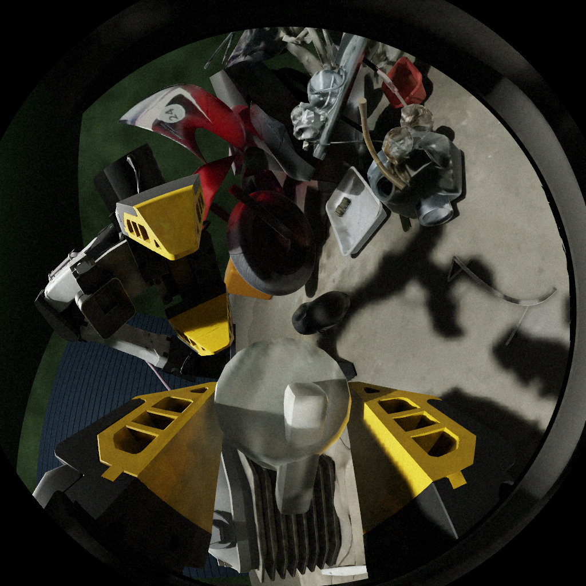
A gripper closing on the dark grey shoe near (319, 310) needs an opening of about 12 centimetres.
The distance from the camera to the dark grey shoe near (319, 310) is 76 centimetres.
